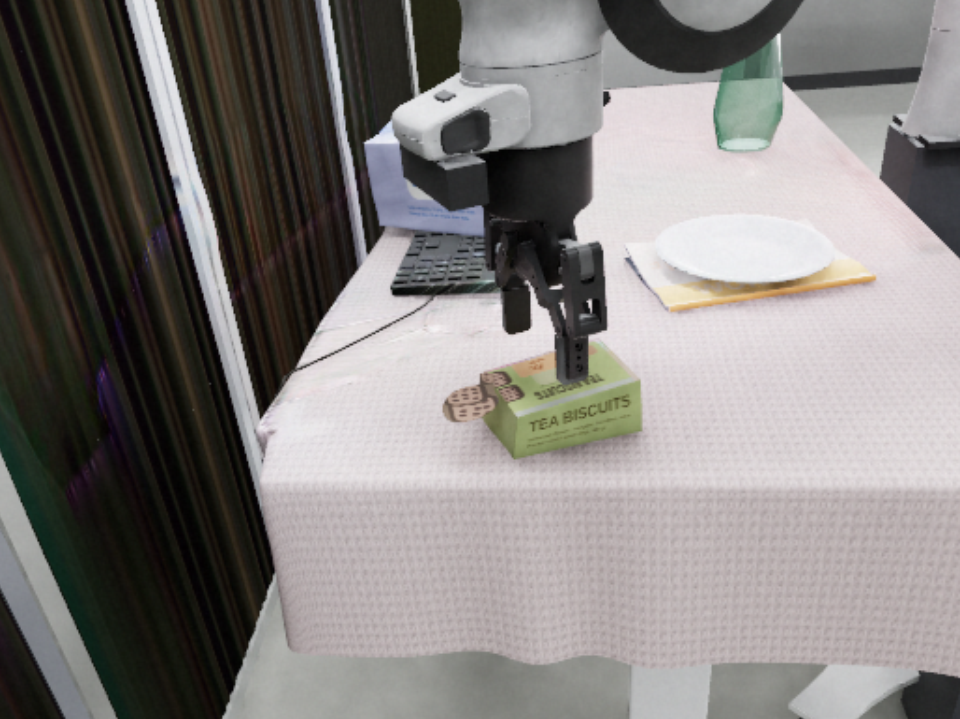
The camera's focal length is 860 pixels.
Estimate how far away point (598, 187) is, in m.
1.186
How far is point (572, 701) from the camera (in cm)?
135.2
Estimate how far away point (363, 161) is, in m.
1.775
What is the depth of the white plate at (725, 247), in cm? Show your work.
True span ≈ 17.5 cm
Edge pixels: (656, 248), (834, 248)
Span in the image = 834 − 656 = 178 px
Distance from the camera = focal length × true span ÷ span in the image = 860 × 17.5 ÷ 178 = 84.6 cm
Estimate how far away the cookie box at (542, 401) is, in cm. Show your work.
True span ≈ 14.3 cm
Edge pixels: (451, 422), (640, 380)
Span in the image = √((640 − 451)² + (422 − 380)²) = 194 px
Distance from the camera = focal length × true span ÷ span in the image = 860 × 14.3 ÷ 194 = 63.4 cm
